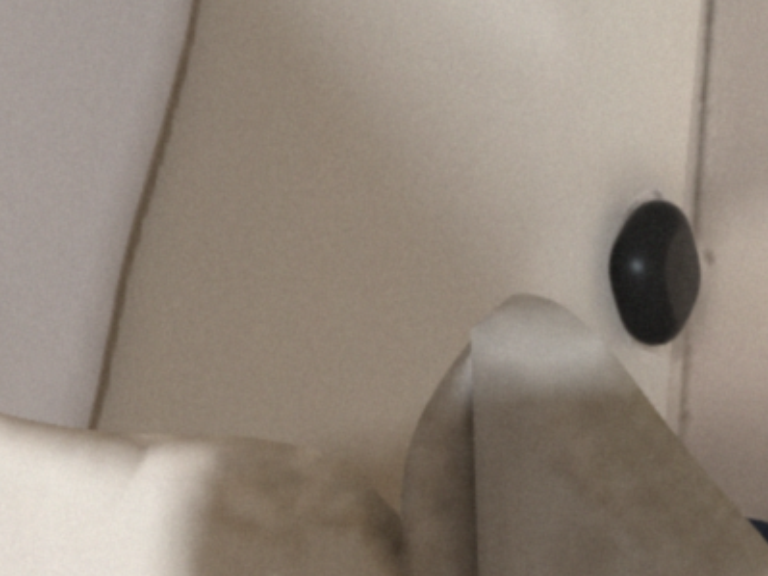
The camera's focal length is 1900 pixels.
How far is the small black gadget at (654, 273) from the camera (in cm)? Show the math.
Actual size: about 6.2 cm
Opposite edges: (654, 198), (654, 346)
Apparent size = 346 - 198 = 148 px
Distance from the camera = focal length * actual size / apparent size = 1900 * 6.2 / 148 = 79.6 cm
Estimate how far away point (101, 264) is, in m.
0.485
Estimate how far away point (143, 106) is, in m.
0.504
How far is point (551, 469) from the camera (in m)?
0.212
